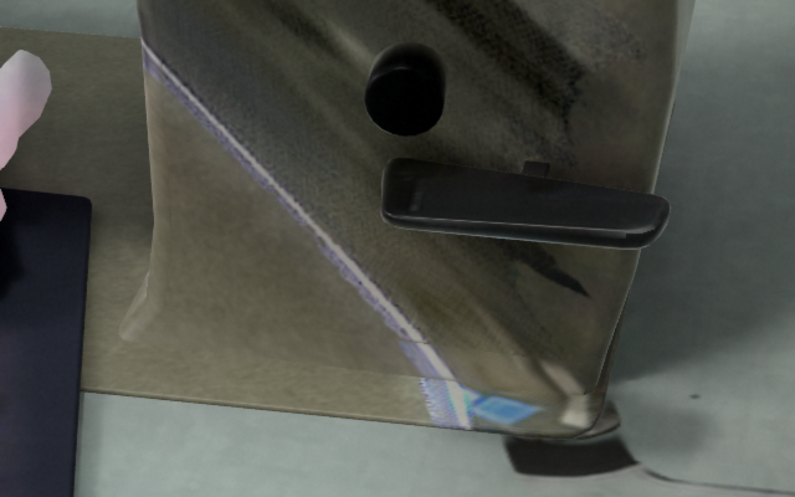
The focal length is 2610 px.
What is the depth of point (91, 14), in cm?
79.5
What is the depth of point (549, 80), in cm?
58.7
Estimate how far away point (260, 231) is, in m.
0.625
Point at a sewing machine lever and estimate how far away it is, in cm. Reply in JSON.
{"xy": [424, 184], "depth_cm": 58.5}
